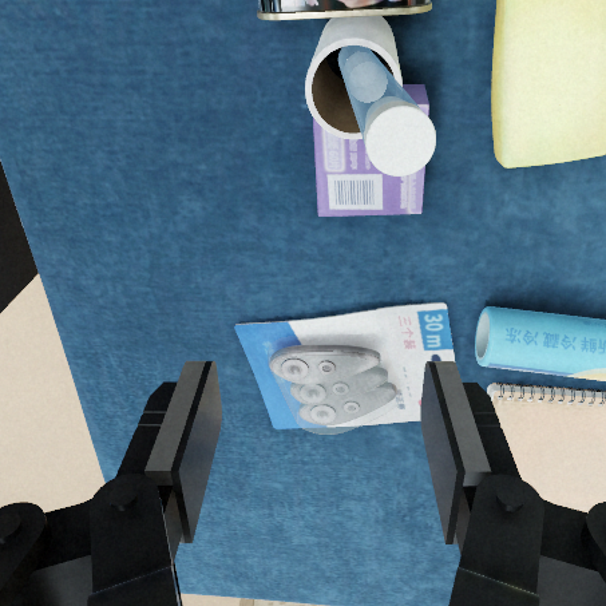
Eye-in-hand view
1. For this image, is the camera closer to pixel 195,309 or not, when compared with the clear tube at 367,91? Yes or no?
no
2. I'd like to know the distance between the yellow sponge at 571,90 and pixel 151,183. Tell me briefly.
28.2 centimeters
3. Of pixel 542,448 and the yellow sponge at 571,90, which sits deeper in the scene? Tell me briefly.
I'd go with pixel 542,448.
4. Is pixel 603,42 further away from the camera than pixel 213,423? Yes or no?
yes
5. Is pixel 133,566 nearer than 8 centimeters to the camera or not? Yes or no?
no
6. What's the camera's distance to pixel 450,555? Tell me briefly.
Its depth is about 63.3 centimeters.
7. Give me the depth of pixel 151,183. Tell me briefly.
Maybe 41.3 centimeters.
